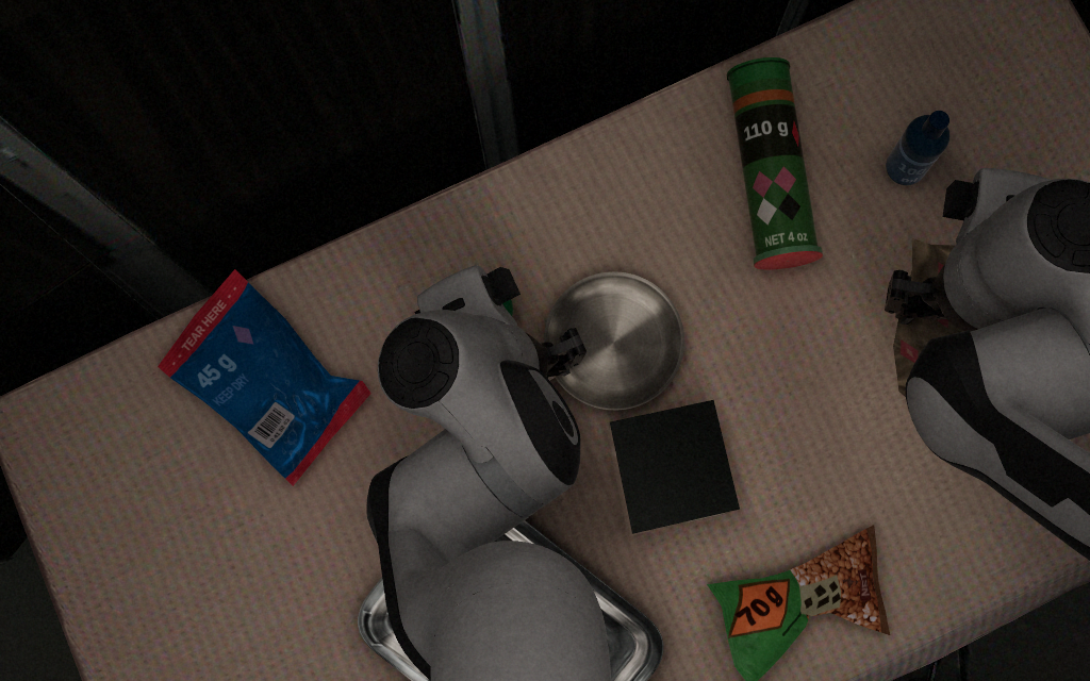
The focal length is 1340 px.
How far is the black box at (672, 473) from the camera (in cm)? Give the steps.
Actual span ~ 10.8 cm
Edge pixels: (659, 411), (683, 523)
Span in the image = sqrt((683 - 659)**2 + (523 - 411)**2) = 115 px
Distance from the camera = focal length * actual span / span in the image = 1340 * 10.8 / 115 = 125.8 cm
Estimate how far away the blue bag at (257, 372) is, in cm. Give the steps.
Actual span ~ 19.1 cm
Edge pixels: (193, 316), (332, 437)
Span in the image = sqrt((332 - 193)**2 + (437 - 316)**2) = 184 px
Distance from the camera = focal length * actual span / span in the image = 1340 * 19.1 / 184 = 139.1 cm
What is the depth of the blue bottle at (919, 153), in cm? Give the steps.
Actual span ~ 4.2 cm
Edge pixels: (899, 139), (934, 163)
Span in the image = sqrt((934 - 899)**2 + (163 - 139)**2) = 42 px
Distance from the camera = focal length * actual span / span in the image = 1340 * 4.2 / 42 = 134.0 cm
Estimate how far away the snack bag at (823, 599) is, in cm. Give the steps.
Actual span ~ 16.0 cm
Edge pixels: (727, 633), (877, 581)
Span in the image = sqrt((877 - 727)**2 + (633 - 581)**2) = 159 px
Distance from the camera = focal length * actual span / span in the image = 1340 * 16.0 / 159 = 134.8 cm
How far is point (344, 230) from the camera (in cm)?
197.4
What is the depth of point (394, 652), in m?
1.31
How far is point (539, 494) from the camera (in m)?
1.03
